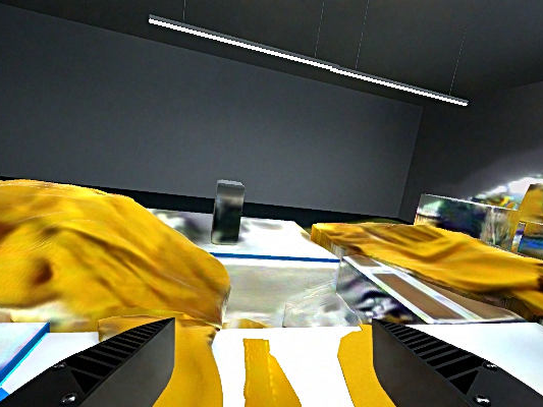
**Question:** distance from the yellow thread cone at (537, 207) to the spot at (171, 277) (mm)?
**Answer:** 1515 millimeters

**Question:** distance from the spot at (538, 306) to the spot at (67, 404) (mm)?
**Answer:** 920 millimeters

**Question:** distance from the spot at (428, 391) to the spot at (217, 292) (mm)?
**Answer:** 594 millimeters

**Question:** distance from the spot at (442, 381) to the spot at (426, 403) (mm)?
**Answer:** 14 millimeters

**Question:** How much distance separates the camera from the spot at (428, 391) (mm)?
**Answer:** 82 millimeters

**Question:** I'd like to know how much farther the yellow thread cone at (537, 207) is than the spot at (171, 277) from where the camera is. Measure in mm.
**Answer:** 538 millimeters

